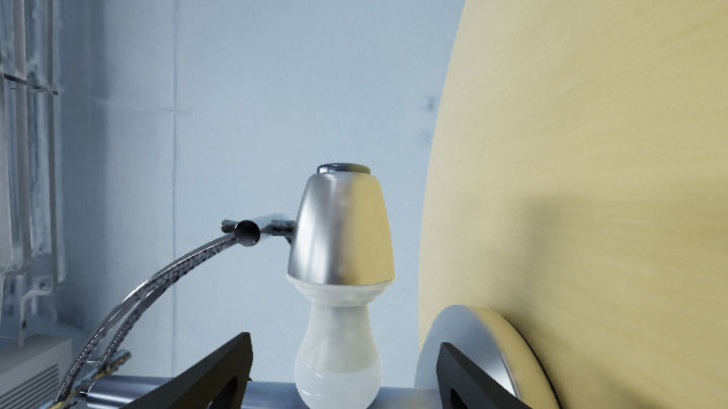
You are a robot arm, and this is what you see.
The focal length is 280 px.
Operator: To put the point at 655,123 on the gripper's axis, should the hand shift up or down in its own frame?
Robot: up
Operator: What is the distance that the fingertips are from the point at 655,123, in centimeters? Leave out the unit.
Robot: 12.8
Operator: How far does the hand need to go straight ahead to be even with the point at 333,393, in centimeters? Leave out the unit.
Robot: 1.1
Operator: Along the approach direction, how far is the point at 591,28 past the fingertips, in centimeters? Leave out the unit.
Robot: 7.2
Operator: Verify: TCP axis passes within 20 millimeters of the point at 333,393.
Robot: No.
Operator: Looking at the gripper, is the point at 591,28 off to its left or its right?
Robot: right
